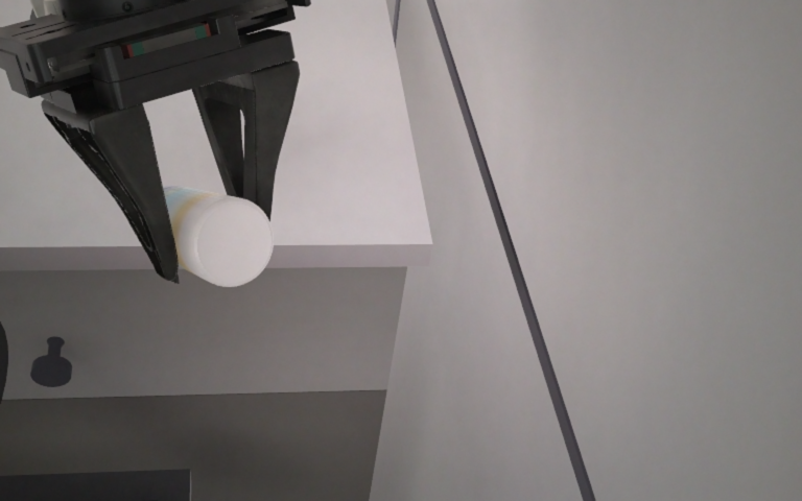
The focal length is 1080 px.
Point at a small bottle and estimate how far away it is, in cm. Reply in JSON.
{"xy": [222, 247], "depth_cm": 39.0}
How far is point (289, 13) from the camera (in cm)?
40.1
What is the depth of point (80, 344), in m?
0.627
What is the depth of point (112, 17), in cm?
35.7
